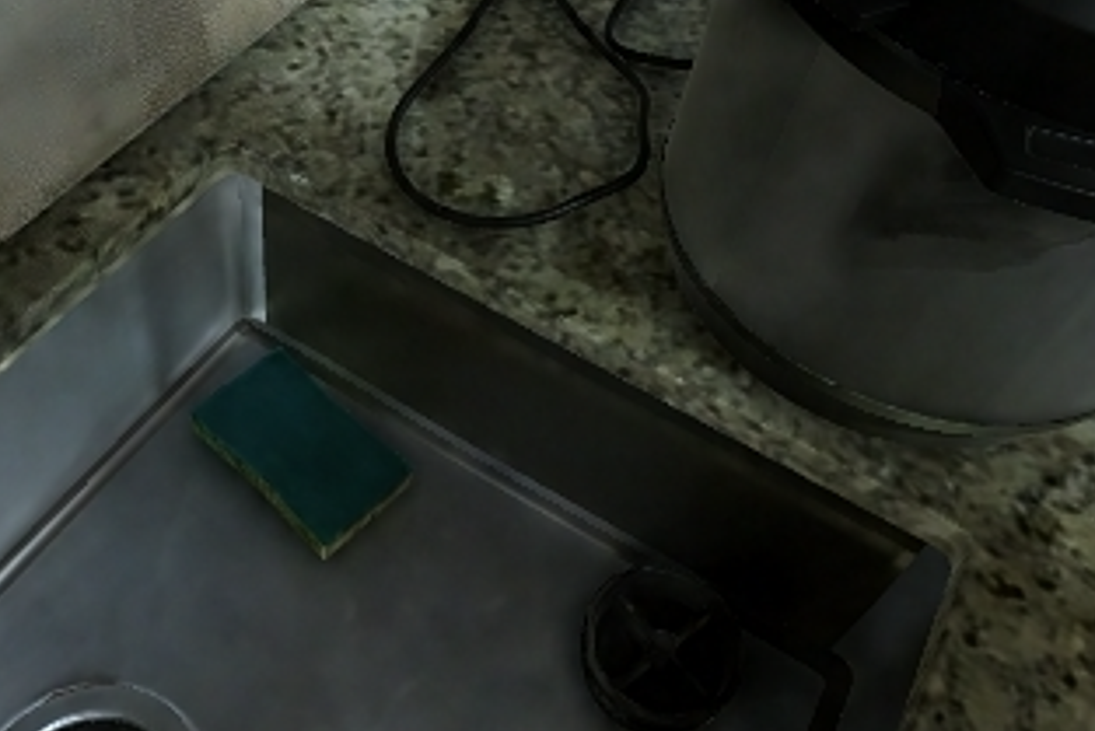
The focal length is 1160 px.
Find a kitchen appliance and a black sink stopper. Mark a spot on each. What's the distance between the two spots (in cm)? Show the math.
Kitchen appliance: at (995, 327), depth ≈ 42.9 cm
Black sink stopper: at (634, 627), depth ≈ 59.1 cm
Difference across the image ≈ 19.4 cm
Depth difference = 59.1 - 42.9 = 16.2 cm
Total distance = √(difference across the image² + depth difference²) = √(19.4² + 16.2²) = 25.3 cm
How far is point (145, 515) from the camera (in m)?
0.632
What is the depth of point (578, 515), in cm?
64.2
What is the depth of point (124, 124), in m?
0.591
